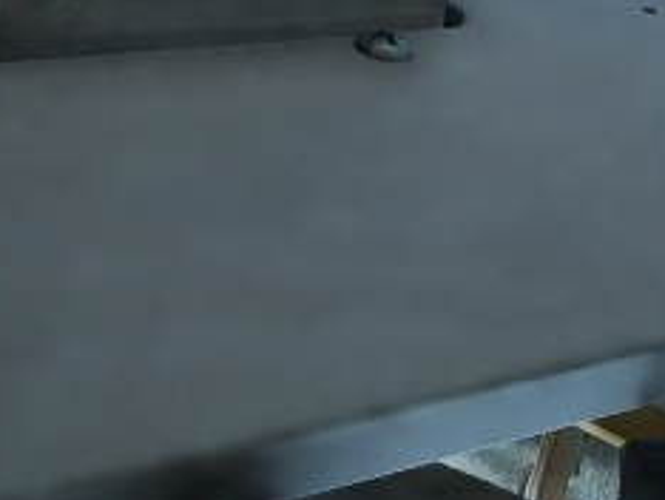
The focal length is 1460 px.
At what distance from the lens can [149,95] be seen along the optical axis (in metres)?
0.192

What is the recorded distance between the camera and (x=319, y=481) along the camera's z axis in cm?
14.1

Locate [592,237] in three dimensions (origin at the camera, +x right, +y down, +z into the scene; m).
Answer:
(0.032, -0.002, 0.181)

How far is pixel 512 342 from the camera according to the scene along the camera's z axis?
15.6 centimetres

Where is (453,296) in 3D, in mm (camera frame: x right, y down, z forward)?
(13, 5, 162)

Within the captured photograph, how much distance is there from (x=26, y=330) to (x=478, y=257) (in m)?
0.056

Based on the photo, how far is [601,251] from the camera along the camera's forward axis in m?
0.178

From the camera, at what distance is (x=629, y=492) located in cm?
16.5

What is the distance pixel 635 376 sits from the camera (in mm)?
162

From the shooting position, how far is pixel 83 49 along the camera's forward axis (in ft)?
0.663

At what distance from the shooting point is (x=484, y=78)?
219 millimetres

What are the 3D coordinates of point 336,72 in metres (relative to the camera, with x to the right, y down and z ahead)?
(0.001, -0.026, 0.211)

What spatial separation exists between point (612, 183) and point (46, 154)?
0.245 ft

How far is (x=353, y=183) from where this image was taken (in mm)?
181
